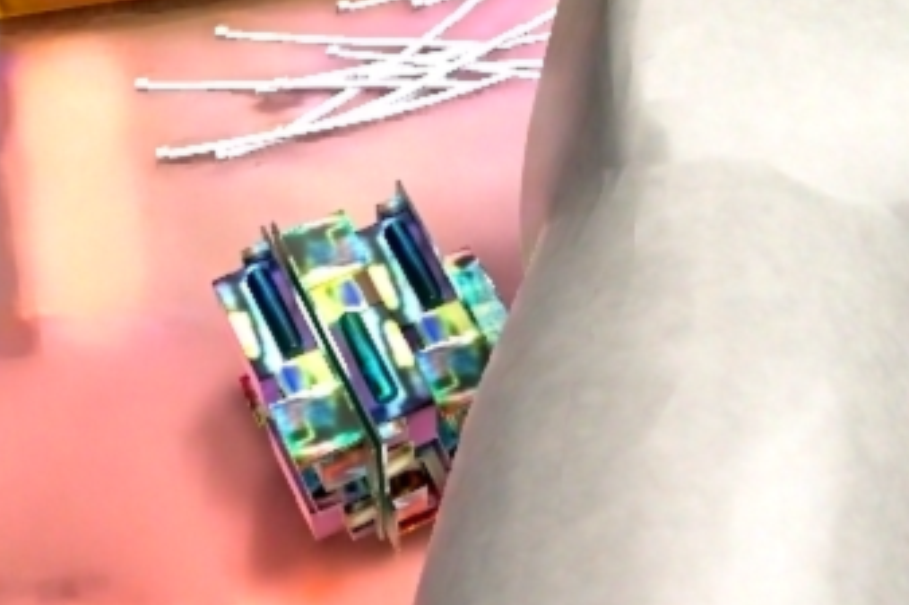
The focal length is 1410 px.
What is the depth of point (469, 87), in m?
0.614
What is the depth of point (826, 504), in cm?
23.9
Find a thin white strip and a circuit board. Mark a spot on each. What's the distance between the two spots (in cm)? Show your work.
Thin white strip: pixel (240, 141), depth ≈ 59.9 cm
Circuit board: pixel (315, 434), depth ≈ 44.4 cm
Gap across the image ≈ 12.6 cm
Depth gap = 59.9 − 44.4 = 15.5 cm
Total distance = √(gap across the image² + depth gap²) = √(12.6² + 15.5²) = 20.0 cm
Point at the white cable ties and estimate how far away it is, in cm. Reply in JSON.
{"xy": [399, 65], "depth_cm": 62.2}
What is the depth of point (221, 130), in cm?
60.8
